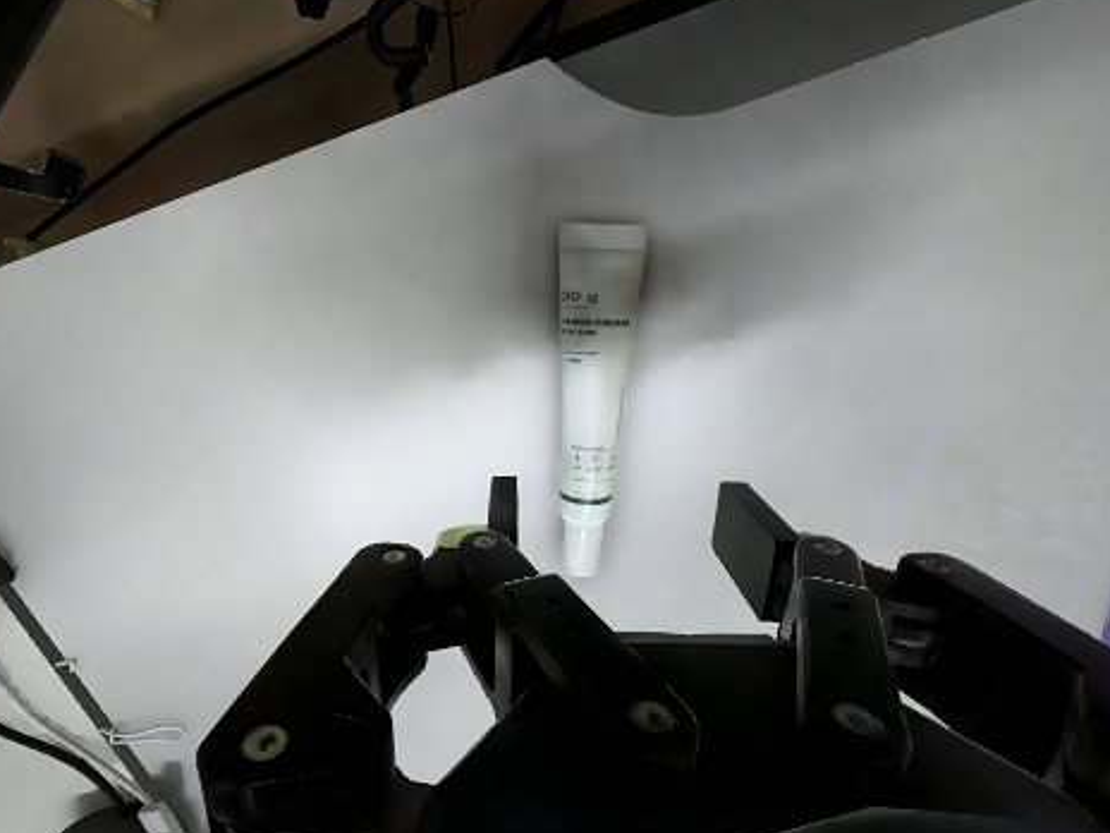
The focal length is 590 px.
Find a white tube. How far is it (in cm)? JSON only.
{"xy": [599, 355], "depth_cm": 22.8}
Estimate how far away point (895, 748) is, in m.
0.070
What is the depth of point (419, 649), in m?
0.121
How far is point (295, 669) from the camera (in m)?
0.087
